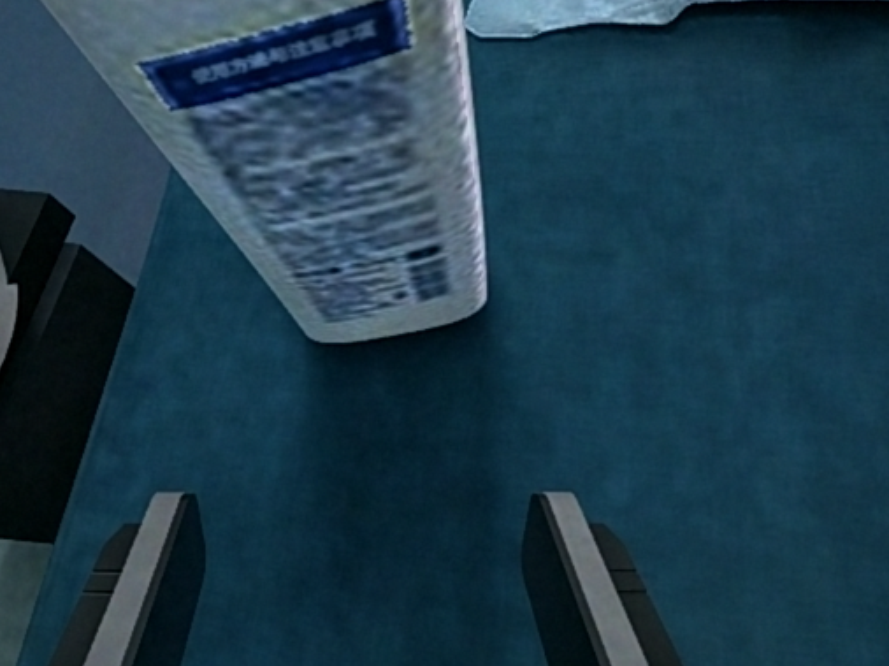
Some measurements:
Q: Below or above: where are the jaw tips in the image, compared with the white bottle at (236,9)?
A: Below
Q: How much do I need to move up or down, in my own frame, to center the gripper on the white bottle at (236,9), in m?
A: Up: 0.088m
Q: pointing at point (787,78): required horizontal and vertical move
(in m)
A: Right: 0.174m; up: 0.058m
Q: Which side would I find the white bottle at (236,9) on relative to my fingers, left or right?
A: Left
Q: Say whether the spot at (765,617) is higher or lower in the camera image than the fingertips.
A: Lower
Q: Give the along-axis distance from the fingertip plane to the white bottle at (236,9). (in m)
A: 0.034m
